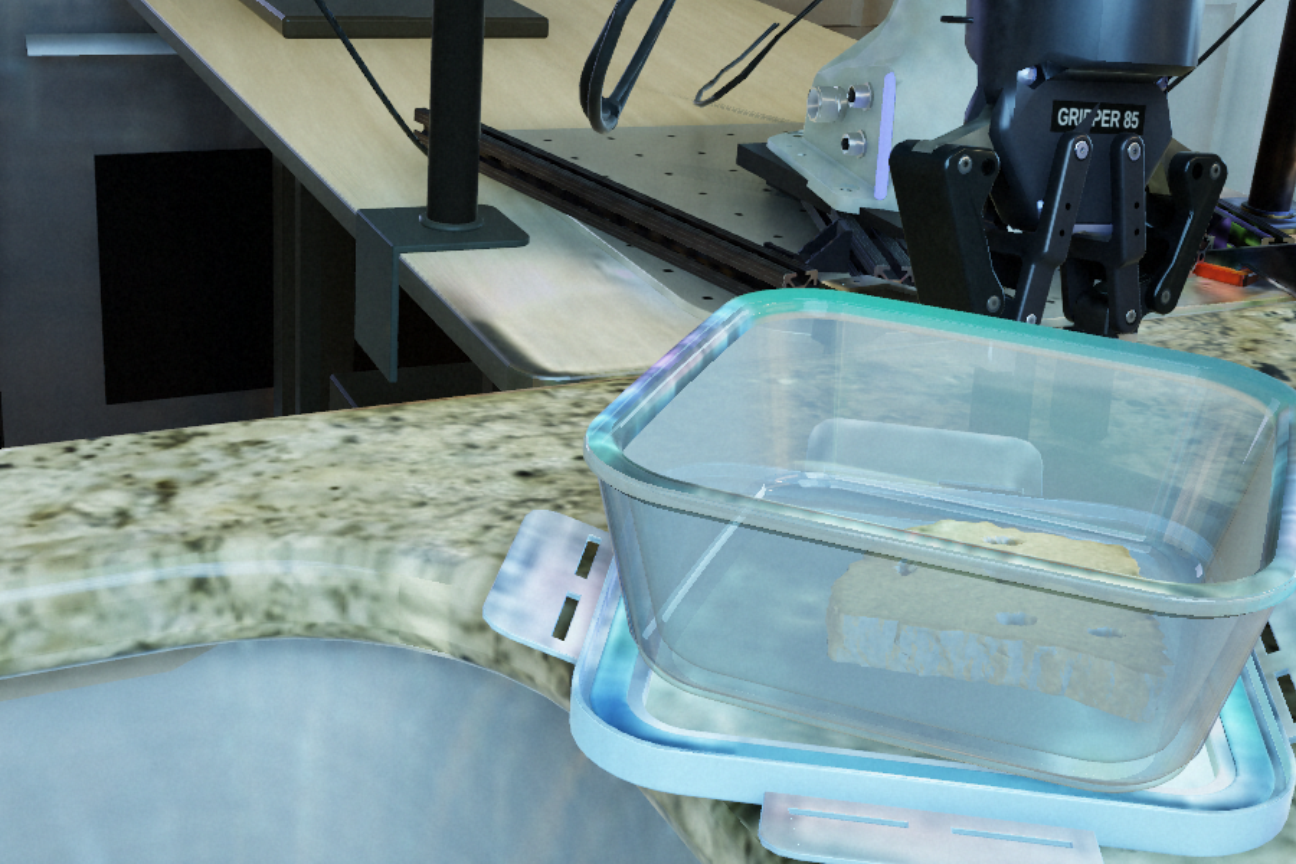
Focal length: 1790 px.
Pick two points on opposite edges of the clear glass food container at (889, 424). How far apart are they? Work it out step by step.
Physical span ≈ 15.2 cm
Edges: (590, 469), (1287, 598)
Apparent span = √((1287 - 590)² + (598 - 469)²) = 709 px
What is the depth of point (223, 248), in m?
2.11
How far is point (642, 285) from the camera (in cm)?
102.0
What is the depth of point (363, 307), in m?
1.10
